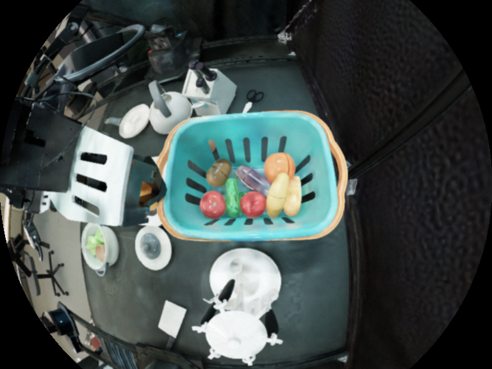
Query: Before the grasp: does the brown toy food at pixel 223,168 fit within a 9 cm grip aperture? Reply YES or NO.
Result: YES
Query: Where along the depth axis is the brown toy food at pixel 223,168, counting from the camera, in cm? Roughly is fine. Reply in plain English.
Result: 31 cm or so.
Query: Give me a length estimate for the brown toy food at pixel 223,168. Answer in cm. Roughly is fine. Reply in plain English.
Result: around 6 cm
